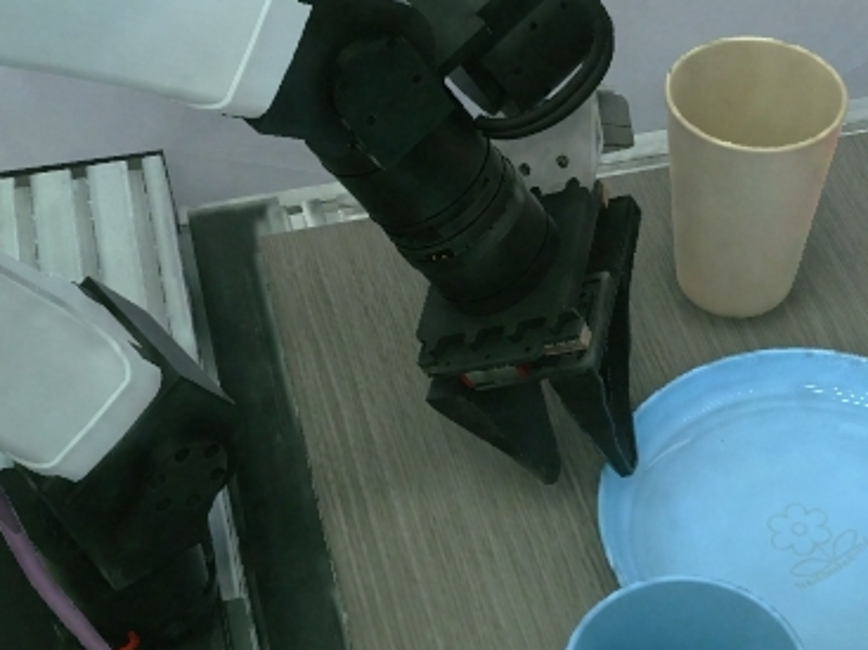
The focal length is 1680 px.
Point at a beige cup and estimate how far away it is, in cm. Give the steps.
Location: (753, 232)
Edges: (756, 37), (756, 314)
Apparent size = 314 - 37 = 277 px
Physical size: about 14.1 cm
Depth = focal length * physical size / apparent size = 1680 * 14.1 / 277 = 85.5 cm
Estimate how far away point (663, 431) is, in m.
0.809
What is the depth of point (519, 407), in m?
0.755
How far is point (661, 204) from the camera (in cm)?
94.0
